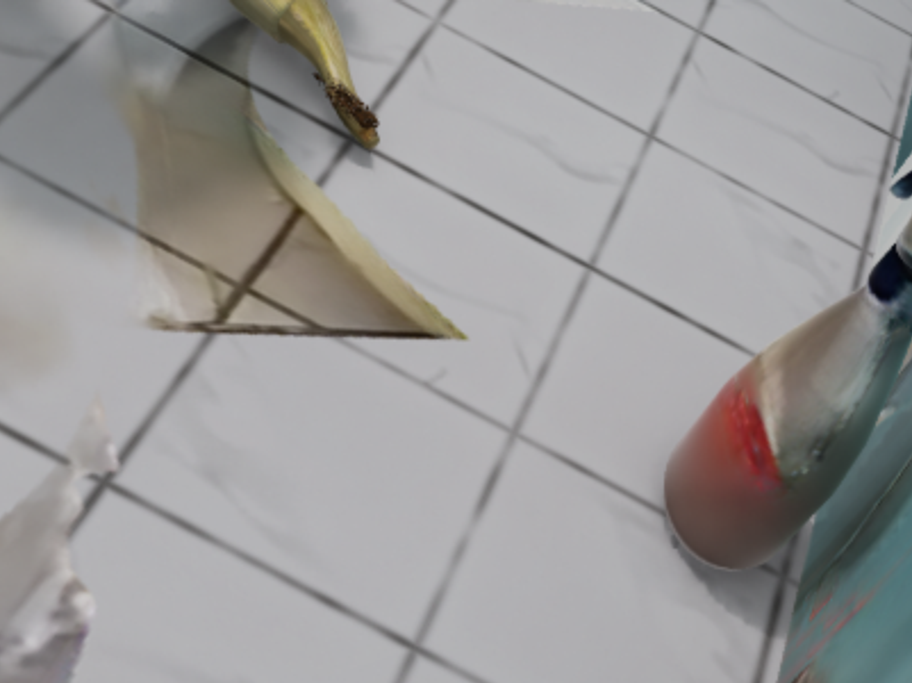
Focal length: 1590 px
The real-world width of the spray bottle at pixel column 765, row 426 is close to 70 mm.
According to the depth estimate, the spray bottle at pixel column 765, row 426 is 710 mm from the camera.
